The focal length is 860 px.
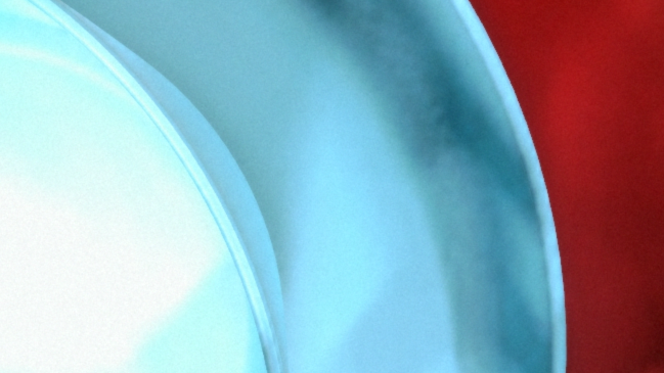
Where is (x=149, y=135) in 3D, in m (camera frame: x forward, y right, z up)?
(0.135, -0.029, 0.008)

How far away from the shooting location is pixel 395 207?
133 millimetres

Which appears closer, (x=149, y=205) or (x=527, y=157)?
(x=527, y=157)

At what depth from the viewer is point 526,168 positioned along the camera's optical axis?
109mm

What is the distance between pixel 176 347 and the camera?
14.1 cm

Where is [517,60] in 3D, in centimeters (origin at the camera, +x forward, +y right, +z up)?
(13.0, 2.8, 1.9)

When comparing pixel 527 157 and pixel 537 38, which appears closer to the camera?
pixel 527 157

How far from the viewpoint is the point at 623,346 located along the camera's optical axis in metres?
0.14

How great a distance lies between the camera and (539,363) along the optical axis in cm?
11.7

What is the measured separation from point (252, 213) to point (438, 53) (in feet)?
0.12

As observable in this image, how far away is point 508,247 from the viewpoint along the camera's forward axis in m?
0.12

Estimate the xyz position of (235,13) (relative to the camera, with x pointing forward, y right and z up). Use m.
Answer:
(0.133, -0.015, 0.027)

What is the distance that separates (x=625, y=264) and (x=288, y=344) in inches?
2.17

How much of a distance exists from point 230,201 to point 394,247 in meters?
0.05

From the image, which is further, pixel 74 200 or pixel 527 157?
pixel 74 200

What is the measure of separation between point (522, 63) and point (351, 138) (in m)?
0.03

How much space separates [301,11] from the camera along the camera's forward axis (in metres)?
0.13

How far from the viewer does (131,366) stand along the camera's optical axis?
0.14m

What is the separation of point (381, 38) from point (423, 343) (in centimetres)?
4.8

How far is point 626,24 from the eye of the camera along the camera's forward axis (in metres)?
0.13
